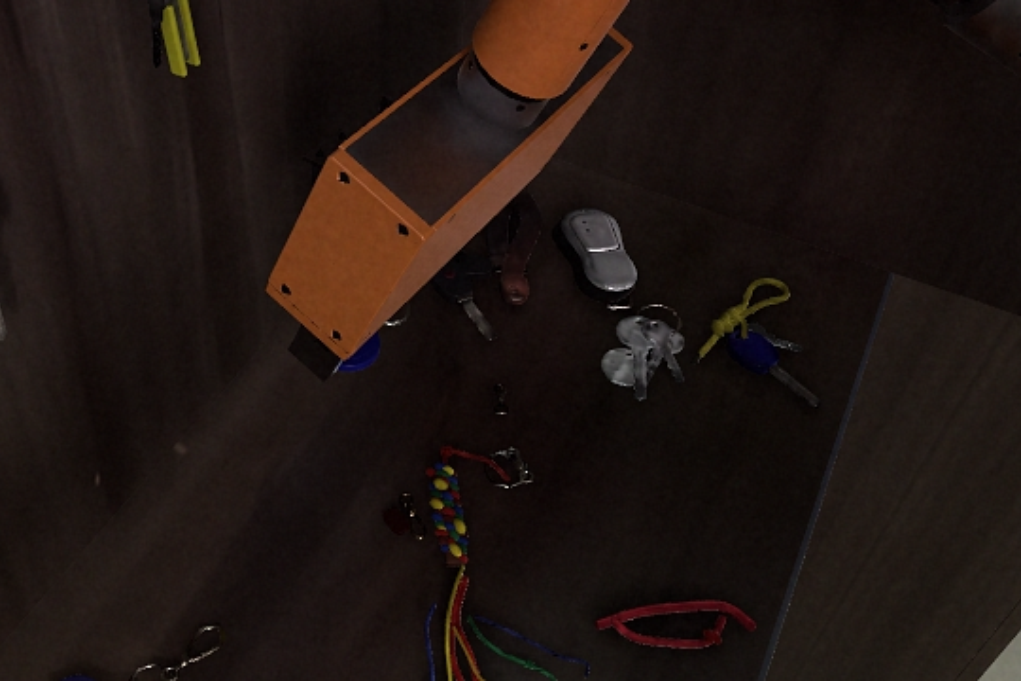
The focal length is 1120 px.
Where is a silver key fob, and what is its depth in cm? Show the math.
Pixel: (607, 279)
Edges: (573, 274), (623, 247)
Size in pixels = sqrt((623 - 573)**2 + (274 - 247)**2) = 57 px
True size ~ 4.1 cm
Distance = focal length * true size / size in pixels = 1120 * 4.1 / 57 = 80.6 cm
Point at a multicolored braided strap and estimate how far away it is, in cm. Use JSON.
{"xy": [443, 483], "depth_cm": 64.3}
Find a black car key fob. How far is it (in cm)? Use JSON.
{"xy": [450, 279], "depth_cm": 76.5}
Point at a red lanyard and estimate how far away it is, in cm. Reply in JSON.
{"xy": [634, 613], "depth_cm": 59.2}
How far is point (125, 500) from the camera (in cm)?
63.7
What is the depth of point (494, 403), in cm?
70.2
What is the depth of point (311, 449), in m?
0.67
